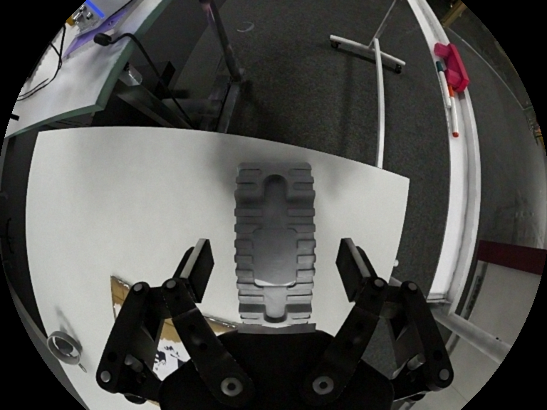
Operator: How far from the camera would you say the mobile whiteboard near column 463, row 245 is, in mm? Number only.
Robot: 233
Operator: How far from the camera would you say the pink block near column 449, row 79 is, in mm? Number only.
Robot: 223
Operator: How far from the camera would you say the white marker near column 454, row 128 is, in mm? Number only.
Robot: 235
Operator: How far from the camera would you say point column 407, row 255 is, in mm? Number only.
Robot: 901
Operator: How far from the camera would you say point column 414, row 84 is, in mm? Number only.
Robot: 917
Operator: How far from the camera would you say point column 242, row 77 is, in mm? Number only.
Robot: 829
